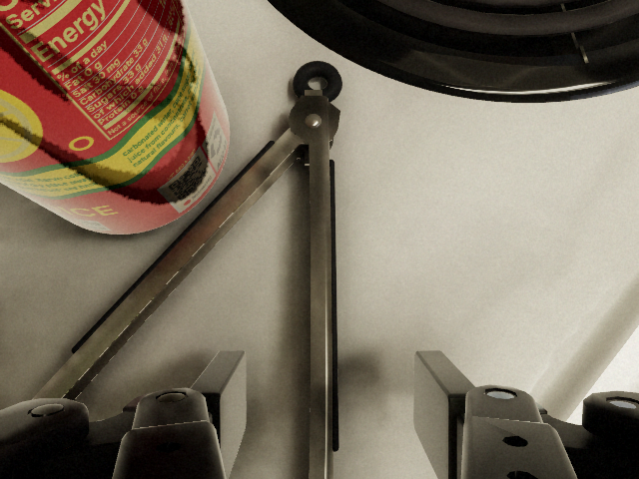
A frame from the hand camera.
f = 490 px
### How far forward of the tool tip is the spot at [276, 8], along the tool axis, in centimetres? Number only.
5.2

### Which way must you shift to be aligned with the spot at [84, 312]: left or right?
left

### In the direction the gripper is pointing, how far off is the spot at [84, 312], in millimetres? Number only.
23

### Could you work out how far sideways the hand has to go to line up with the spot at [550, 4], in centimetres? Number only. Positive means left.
-8.1

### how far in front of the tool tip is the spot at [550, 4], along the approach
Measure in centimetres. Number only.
4.4

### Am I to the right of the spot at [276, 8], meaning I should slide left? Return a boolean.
True

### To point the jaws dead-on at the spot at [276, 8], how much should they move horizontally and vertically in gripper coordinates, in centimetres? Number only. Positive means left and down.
1.9, -12.8

